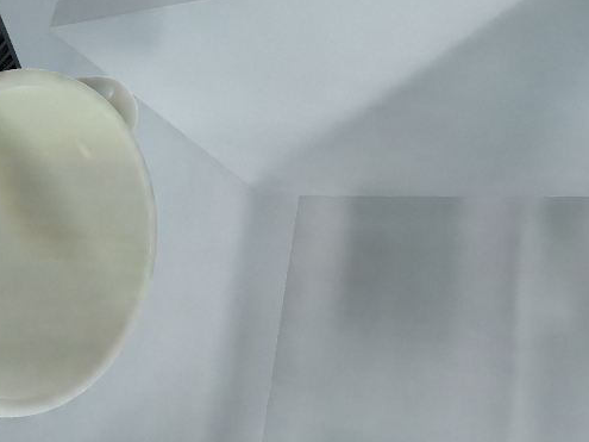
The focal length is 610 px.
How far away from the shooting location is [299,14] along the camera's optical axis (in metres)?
0.25

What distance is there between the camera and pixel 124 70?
323 millimetres

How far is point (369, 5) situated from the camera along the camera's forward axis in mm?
242

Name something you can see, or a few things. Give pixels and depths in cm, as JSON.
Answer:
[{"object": "white shelf rack", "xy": [555, 87], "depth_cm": 28.5}]

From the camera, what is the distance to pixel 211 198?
1.414 feet

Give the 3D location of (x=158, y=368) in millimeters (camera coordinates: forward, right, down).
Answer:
(381, -87, 92)

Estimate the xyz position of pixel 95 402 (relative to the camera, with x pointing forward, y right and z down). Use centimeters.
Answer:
(33.0, -11.0, 9.8)

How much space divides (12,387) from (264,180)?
328 mm

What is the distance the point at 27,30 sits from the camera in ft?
0.91

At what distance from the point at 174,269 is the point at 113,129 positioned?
0.24m

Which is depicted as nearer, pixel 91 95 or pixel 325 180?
pixel 91 95

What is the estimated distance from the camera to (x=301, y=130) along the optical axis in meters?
0.37

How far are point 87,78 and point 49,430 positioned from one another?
0.19m

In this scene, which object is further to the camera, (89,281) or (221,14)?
(221,14)

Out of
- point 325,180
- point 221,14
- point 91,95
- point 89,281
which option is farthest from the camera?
point 325,180

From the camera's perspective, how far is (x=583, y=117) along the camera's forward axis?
1.009 feet

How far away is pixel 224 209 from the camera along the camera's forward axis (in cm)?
44.8
